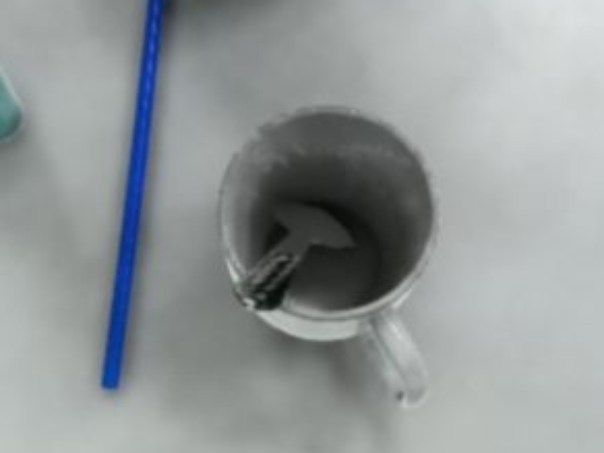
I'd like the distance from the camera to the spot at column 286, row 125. around 555 mm
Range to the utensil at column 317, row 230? around 602 mm
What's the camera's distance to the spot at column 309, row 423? around 619 mm
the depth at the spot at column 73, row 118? around 653 mm
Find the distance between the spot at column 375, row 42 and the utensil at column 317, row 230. around 116 mm
